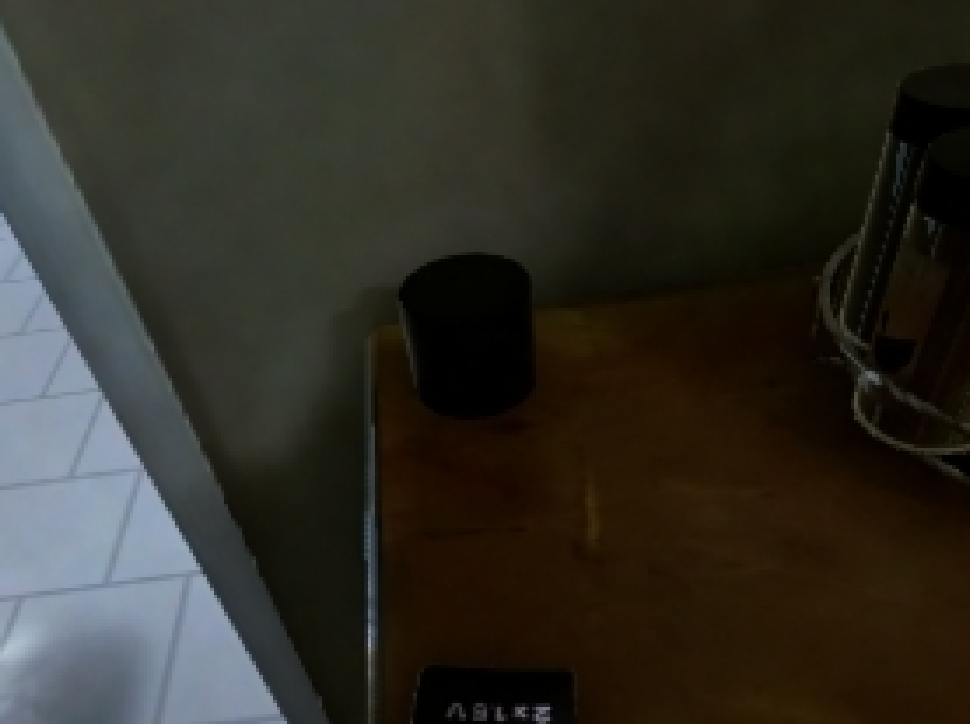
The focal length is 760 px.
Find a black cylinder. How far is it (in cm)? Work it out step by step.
Location: (456, 306)
Endpoints: (458, 255), (485, 415)
Size in the image = √((485 - 458)² + (415 - 255)²) = 162 px
Real size ≈ 6.8 cm
Distance from the camera = focal length · real size / size in the image = 760 · 6.8 / 162 = 31.9 cm
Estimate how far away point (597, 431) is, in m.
0.31
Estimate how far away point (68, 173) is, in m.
0.34
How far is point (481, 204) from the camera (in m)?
0.37
